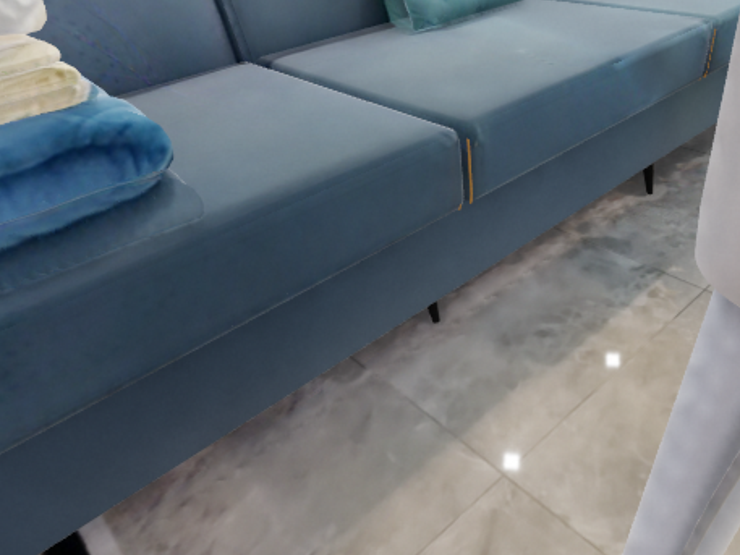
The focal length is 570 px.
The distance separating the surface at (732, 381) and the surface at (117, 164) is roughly 61.0 centimetres.
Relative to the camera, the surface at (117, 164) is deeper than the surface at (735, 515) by 44.3 centimetres.
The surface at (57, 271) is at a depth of 65.8 centimetres.
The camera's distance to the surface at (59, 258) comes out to 64.7 centimetres.
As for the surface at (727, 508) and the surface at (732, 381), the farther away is the surface at (727, 508).
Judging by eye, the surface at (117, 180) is 64.5 centimetres from the camera.
